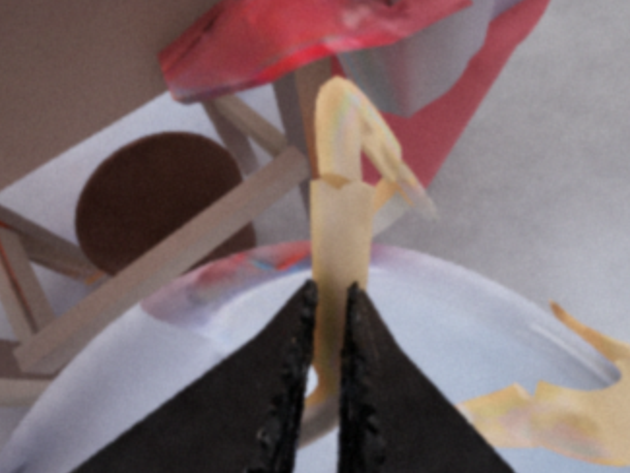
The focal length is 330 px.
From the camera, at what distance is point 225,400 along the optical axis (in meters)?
0.043

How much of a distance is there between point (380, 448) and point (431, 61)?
241 millimetres

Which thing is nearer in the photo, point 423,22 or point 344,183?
point 344,183

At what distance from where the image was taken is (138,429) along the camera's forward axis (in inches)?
1.49

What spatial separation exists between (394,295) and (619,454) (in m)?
0.110

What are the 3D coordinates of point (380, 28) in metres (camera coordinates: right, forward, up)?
(0.031, 0.159, 0.098)

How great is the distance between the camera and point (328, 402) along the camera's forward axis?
9.8 cm

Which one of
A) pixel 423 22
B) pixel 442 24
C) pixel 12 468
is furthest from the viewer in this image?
pixel 442 24

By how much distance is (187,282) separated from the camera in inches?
5.96

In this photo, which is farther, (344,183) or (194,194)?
(194,194)

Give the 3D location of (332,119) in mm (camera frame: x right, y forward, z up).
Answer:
(5, 85, 30)

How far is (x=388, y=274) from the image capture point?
0.535 ft

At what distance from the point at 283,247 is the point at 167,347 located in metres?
0.094

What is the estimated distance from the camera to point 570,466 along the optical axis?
17.4 cm

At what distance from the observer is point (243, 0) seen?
0.156 m

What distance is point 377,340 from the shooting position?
6.2 cm

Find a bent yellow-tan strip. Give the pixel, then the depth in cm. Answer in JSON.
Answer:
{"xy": [347, 212], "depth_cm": 8.4}

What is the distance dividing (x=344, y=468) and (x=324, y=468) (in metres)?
0.415
